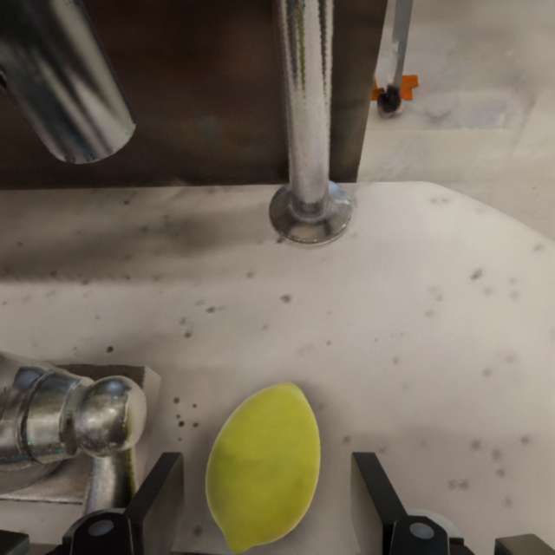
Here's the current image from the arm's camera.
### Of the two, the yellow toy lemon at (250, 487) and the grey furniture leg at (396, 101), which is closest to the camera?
yellow toy lemon

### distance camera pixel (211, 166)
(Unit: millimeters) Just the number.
219

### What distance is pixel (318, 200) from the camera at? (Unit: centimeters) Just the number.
19.6

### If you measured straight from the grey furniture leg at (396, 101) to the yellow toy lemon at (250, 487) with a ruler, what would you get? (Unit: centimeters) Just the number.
102.5

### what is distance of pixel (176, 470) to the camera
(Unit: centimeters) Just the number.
12.0

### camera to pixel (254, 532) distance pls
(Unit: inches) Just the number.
4.9

